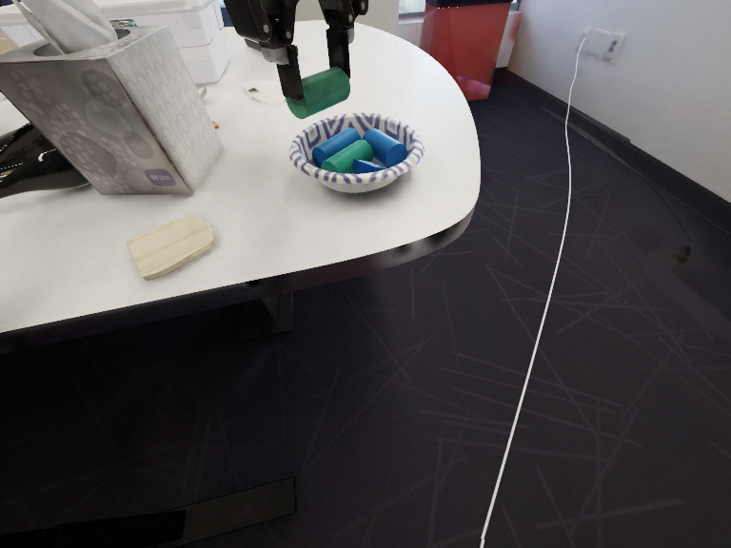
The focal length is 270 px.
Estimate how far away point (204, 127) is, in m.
0.34
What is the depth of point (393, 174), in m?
0.27
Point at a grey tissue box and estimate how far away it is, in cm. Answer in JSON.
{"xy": [126, 98], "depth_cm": 23.9}
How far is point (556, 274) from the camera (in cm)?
114.9
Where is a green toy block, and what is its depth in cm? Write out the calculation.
Pixel: (315, 87)
Endpoints: (288, 105), (348, 78)
Apparent size = sqrt((348 - 288)^2 + (105 - 78)^2) = 66 px
True size ≈ 6.5 cm
Depth = focal length * true size / apparent size = 270 * 6.5 / 66 = 26.6 cm
